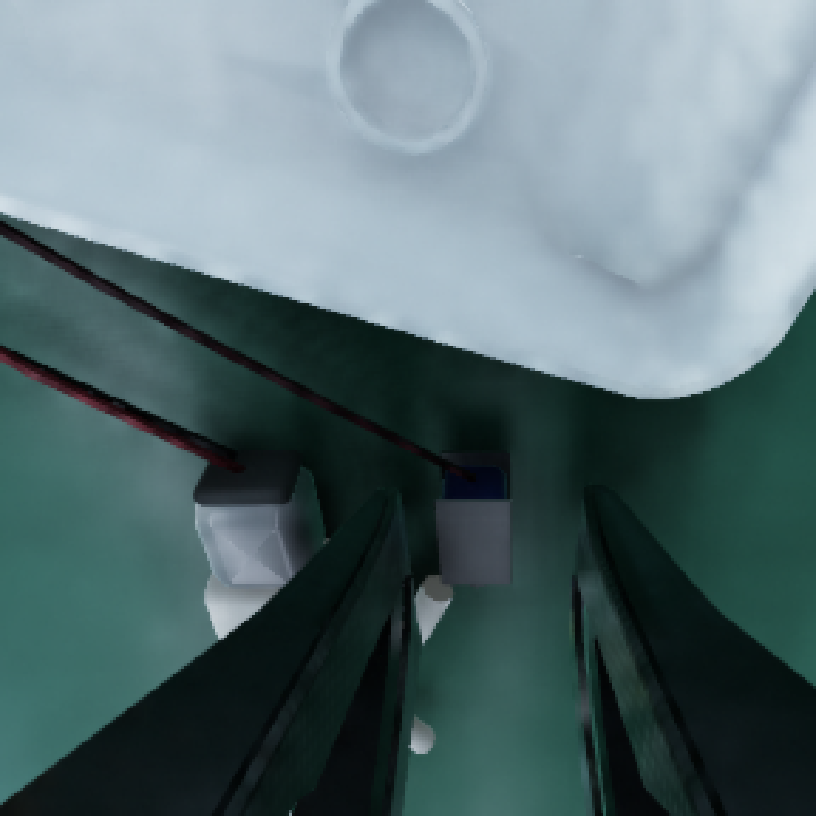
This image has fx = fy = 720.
lateral offset of the point at (534, 602) from the gripper fingers?
Answer:
right 8 millimetres
Estimate the distance from the camera to the point at (551, 531).
Answer:
~112 millimetres
How far left or right of the fingertips is the point at (551, 531)?
Answer:
right 10 millimetres
Is the point at (534, 602) beyond where the jaws end up after a 20 millimetres advance along their pointing direction?
Answer:
no
